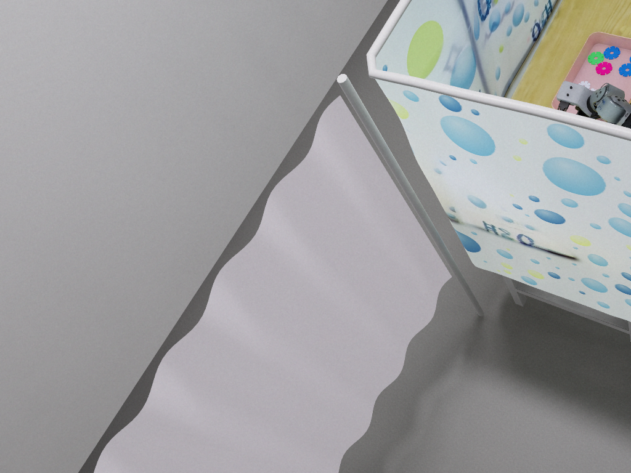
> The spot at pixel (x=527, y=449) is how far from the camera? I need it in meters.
2.37
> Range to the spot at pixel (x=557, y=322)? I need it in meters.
2.51
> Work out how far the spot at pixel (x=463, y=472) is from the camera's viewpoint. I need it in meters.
2.42
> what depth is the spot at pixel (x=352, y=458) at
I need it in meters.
2.58
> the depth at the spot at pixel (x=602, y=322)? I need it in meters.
2.29
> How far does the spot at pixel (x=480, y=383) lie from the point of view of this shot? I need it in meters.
2.52
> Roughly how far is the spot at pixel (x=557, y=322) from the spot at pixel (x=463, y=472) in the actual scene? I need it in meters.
0.58
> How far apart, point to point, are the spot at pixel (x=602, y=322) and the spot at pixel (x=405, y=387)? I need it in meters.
0.70
